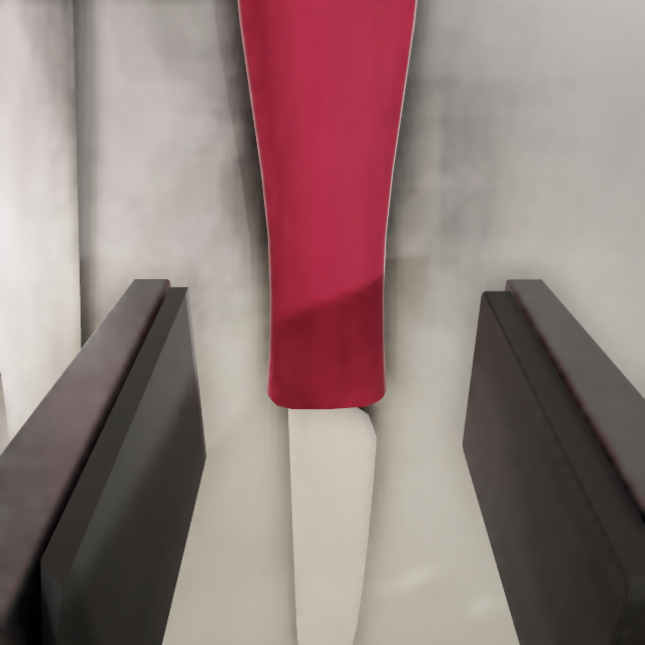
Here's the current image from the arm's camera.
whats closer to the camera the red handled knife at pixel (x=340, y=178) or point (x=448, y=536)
red handled knife at pixel (x=340, y=178)
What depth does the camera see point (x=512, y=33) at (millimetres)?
76
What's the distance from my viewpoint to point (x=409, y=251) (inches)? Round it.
4
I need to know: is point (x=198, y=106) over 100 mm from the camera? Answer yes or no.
no
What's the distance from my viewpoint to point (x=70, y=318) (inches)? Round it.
4
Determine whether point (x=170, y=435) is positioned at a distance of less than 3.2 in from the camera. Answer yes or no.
yes
